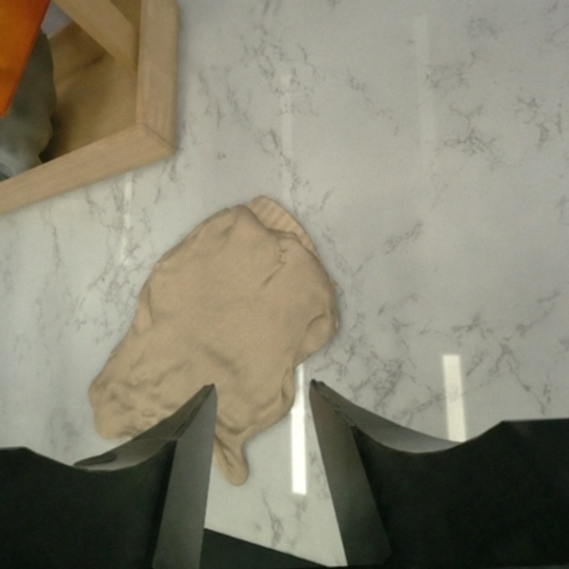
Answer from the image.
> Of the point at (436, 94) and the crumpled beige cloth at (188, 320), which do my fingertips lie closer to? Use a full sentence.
Given the point at (436, 94) and the crumpled beige cloth at (188, 320), the closer one to the gripper is the crumpled beige cloth at (188, 320).
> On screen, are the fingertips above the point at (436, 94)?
No.
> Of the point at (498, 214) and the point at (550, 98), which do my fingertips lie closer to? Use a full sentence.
Given the point at (498, 214) and the point at (550, 98), the closer one to the gripper is the point at (498, 214).
